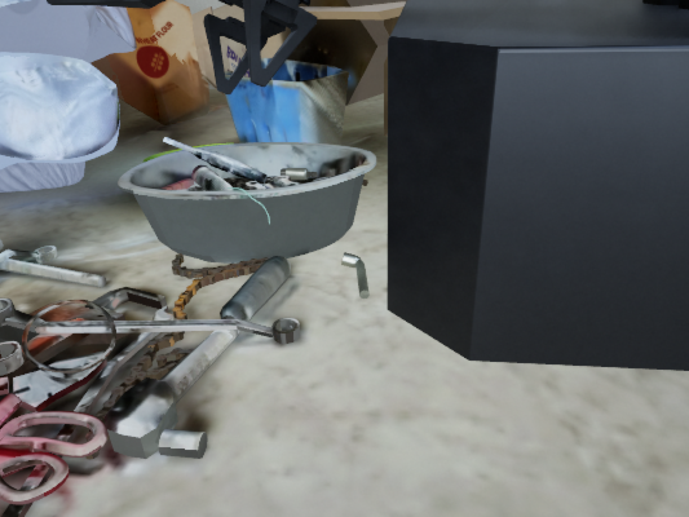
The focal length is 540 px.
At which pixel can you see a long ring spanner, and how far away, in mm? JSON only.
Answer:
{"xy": [278, 332], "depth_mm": 467}

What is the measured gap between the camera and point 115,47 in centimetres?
87.4

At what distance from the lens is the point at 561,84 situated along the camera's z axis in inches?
11.41

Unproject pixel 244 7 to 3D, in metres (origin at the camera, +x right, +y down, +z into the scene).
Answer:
(-0.087, -0.221, 0.480)

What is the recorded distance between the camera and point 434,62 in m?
0.323

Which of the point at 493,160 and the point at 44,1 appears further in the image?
the point at 44,1

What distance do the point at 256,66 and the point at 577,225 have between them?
1.046 feet

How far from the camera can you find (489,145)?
0.310 metres

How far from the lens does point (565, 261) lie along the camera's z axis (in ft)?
1.109

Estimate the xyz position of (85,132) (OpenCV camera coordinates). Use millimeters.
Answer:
(-369, -180, 784)

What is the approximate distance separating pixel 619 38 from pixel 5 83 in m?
0.760

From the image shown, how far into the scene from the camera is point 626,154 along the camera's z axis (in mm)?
303

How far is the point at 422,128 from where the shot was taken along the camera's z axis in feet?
1.144

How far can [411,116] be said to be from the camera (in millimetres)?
353

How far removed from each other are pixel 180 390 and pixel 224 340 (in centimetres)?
6.3

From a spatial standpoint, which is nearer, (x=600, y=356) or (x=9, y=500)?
(x=9, y=500)

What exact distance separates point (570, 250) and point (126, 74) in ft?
3.340

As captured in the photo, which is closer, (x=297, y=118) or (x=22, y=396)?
(x=22, y=396)

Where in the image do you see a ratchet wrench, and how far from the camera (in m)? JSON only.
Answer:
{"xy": [151, 431], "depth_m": 0.362}
